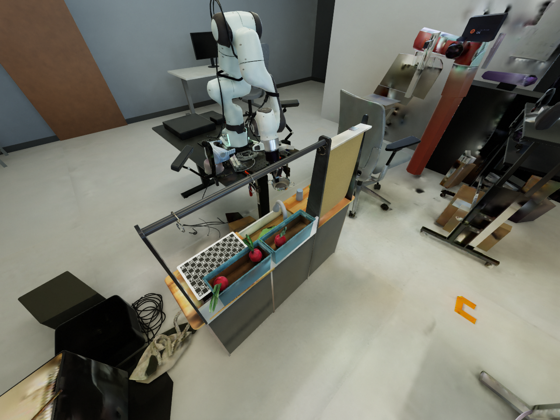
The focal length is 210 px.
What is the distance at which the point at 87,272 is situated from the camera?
1575mm

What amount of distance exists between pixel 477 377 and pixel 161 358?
1.726 meters

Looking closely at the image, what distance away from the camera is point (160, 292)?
1.463 metres

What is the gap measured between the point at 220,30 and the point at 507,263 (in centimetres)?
245.7

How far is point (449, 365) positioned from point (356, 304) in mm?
548

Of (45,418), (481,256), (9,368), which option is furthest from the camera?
(481,256)

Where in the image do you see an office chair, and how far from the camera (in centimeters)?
[355, 106], 144.2 centimeters

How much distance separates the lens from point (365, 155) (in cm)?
160.6

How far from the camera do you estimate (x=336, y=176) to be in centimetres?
104.2

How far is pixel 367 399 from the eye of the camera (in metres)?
1.056

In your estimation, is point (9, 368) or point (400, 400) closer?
point (400, 400)

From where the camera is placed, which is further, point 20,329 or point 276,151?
point 20,329

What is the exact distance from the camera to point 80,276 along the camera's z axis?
5.099 ft

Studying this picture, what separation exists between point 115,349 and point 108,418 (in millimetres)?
283

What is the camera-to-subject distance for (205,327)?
4.264 feet

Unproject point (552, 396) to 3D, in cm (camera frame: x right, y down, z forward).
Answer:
(140.4, 96.0, 106.3)

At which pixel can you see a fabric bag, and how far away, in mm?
(179, 338), 1201 mm

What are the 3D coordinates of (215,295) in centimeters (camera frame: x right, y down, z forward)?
(-22.0, 28.9, 69.9)

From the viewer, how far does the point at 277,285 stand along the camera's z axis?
1151mm
